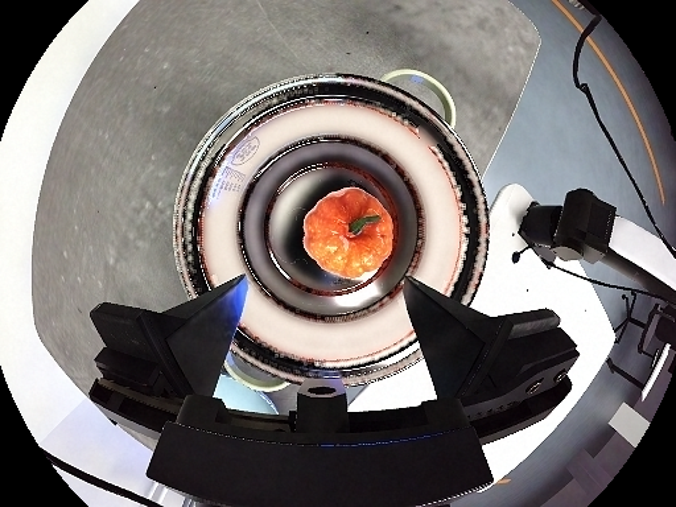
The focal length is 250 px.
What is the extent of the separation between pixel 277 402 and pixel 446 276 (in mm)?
320

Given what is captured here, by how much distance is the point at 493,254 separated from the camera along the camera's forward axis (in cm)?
30.5

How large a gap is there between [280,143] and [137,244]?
0.27 m

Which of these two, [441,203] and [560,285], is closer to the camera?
[441,203]

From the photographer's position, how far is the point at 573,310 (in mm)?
330

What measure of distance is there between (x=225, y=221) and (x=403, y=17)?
1.259ft

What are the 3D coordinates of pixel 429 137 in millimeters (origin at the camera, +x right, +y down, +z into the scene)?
(67, -84, 156)

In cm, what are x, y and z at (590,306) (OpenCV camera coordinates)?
(57.2, 12.1, 33.3)

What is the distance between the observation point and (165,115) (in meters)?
0.25

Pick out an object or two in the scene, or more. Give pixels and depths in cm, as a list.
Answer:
- orange pumpkin (347, 215): 18.6 cm

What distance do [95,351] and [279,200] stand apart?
53.6 cm

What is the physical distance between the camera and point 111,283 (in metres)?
0.29

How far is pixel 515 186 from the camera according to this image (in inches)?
11.39

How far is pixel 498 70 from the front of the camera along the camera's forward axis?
0.26m

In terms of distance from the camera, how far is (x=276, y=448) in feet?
0.09

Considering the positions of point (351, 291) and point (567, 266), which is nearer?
point (351, 291)

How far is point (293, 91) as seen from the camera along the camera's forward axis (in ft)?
0.48

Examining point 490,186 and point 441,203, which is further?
point 490,186
